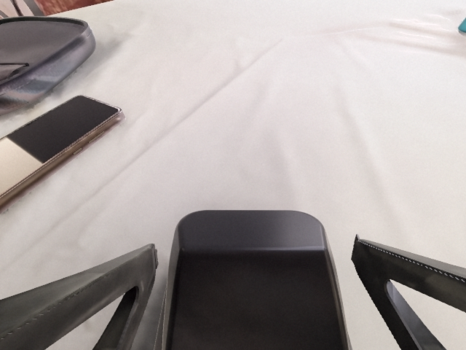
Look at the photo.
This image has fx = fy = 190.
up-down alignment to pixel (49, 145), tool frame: up: 1.4 inches
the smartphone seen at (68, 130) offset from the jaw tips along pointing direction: 5.5 inches
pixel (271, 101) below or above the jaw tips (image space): above
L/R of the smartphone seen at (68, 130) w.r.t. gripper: left
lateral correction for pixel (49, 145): left
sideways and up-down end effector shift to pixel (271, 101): right: 1.7 inches, up: 3.4 inches
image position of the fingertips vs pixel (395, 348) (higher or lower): higher
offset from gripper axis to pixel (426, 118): right: 9.2 inches, up: 2.5 inches
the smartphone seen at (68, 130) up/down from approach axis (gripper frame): up: 2.0 inches
